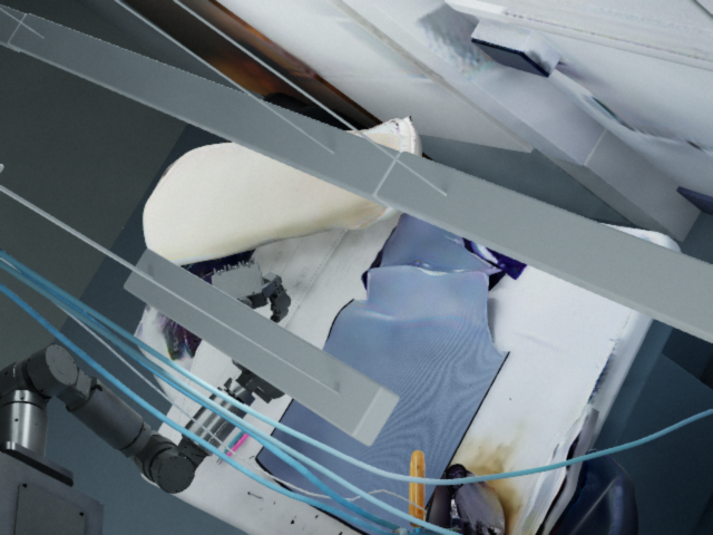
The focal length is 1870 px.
What depth does the camera see the surface at x=426, y=370 at?
A. 4.0 feet
B. 6.6 feet
C. 18.0 feet
D. 10.9 feet
=> D
Work out how far the surface at x=545, y=358 is from the camera's viewpoint.
A. 16.1 feet
B. 4.2 feet
C. 6.5 feet
D. 10.2 feet
=> D
which is nearer, the surface at x=421, y=229 or the surface at x=195, y=399
A. the surface at x=195, y=399
B. the surface at x=421, y=229
=> A
I want to know how far the surface at x=195, y=399 is from the surface at x=426, y=370.
A. 4.1 feet
B. 9.0 feet
C. 2.8 feet
D. 6.1 feet
=> C
The surface at x=241, y=120 vs the surface at x=22, y=23: is the first one farther from the camera?
A. Yes
B. No
=> B
